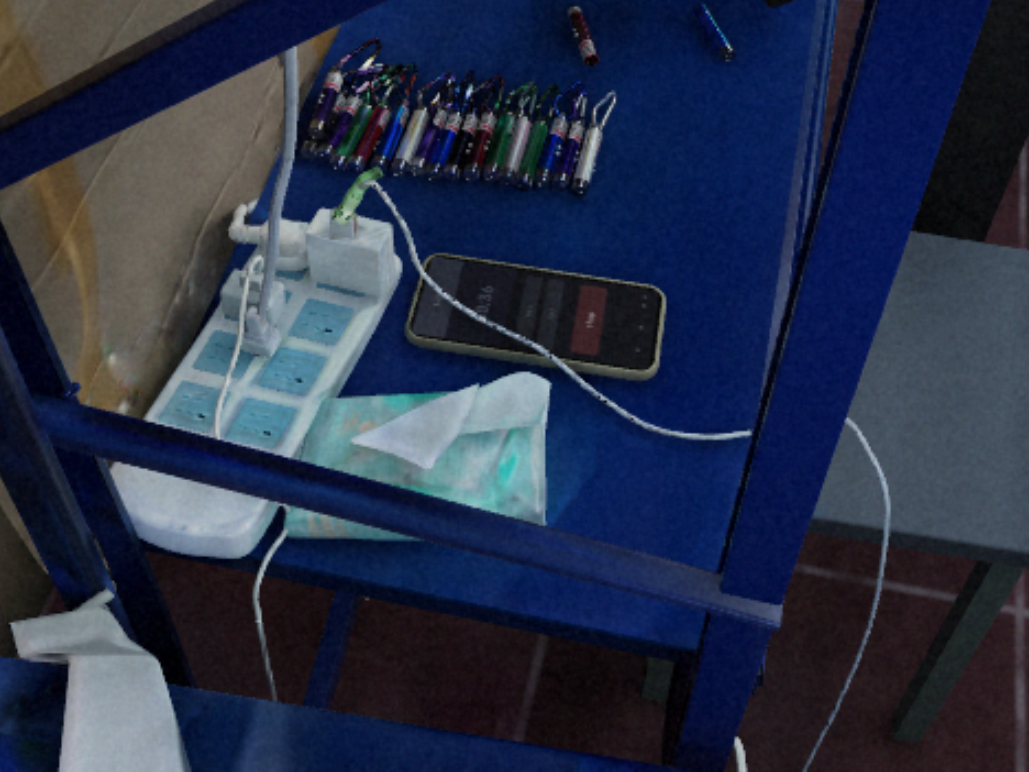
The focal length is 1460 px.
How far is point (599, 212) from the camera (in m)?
1.080
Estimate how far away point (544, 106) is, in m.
1.146
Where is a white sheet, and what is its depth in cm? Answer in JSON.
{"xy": [111, 691], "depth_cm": 75.6}
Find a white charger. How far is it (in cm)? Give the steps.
Position in the image: (337, 258)
Edge pixels: (305, 242), (395, 262)
Apparent size = √((395 - 305)² + (262 - 242)²) = 92 px
True size ≈ 5.9 cm
Distance from the camera = focal length × true size / apparent size = 1460 × 5.9 / 92 = 93.6 cm
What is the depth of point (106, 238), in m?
0.822
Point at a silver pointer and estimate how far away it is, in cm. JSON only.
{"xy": [407, 148], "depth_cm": 108.4}
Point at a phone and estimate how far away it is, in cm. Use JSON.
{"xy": [616, 342], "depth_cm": 99.0}
